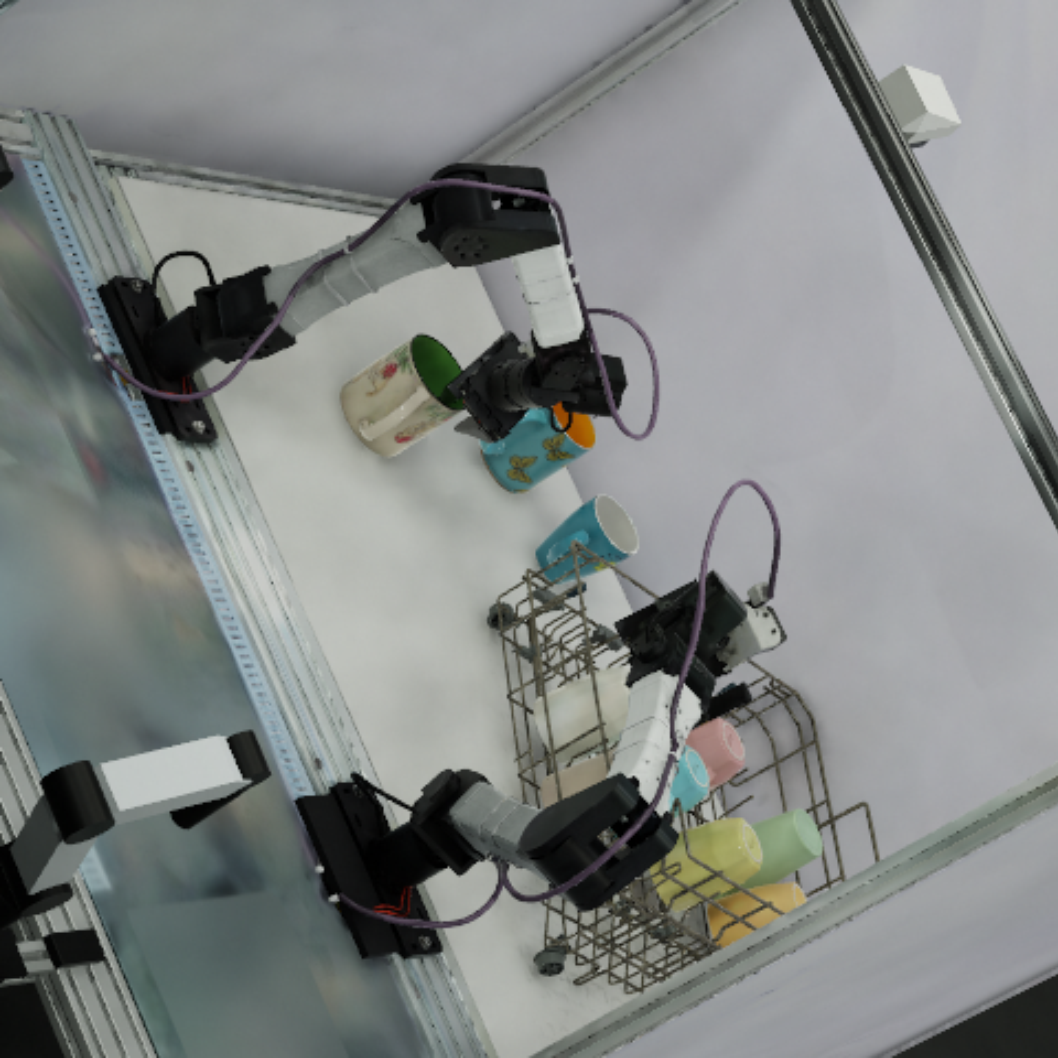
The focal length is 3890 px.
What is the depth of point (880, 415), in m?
4.65
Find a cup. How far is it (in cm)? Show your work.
Location: (411, 375)
Endpoints: (352, 430), (455, 361)
Apparent size = sqrt((455 - 352)**2 + (430 - 361)**2) = 124 px
Physical size ~ 14.9 cm
Distance = focal length * physical size / apparent size = 3890 * 14.9 / 124 = 467.4 cm
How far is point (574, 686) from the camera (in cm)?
434.8
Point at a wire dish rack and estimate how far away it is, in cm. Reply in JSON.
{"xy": [554, 959], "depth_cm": 416.7}
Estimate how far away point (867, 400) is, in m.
4.66
